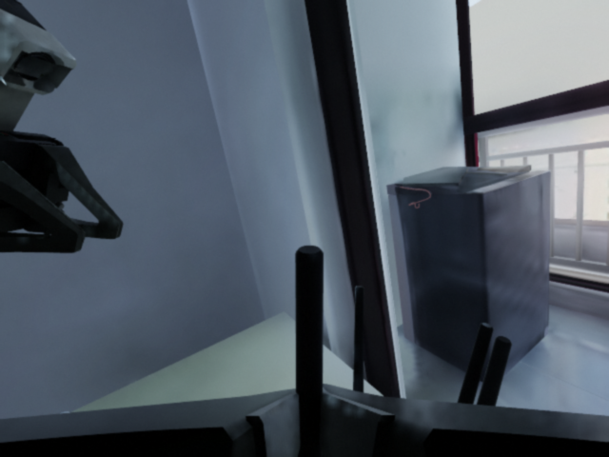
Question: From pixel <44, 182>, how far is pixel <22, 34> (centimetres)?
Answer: Approx. 9.5 centimetres

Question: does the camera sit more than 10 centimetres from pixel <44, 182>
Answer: Yes

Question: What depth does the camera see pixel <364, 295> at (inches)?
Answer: Approx. 27.2 inches

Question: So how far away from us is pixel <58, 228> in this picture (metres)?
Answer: Approx. 0.158 metres

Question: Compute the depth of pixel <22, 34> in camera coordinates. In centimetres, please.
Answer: Approx. 14.0 centimetres

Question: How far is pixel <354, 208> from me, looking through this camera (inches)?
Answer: Approx. 24.9 inches

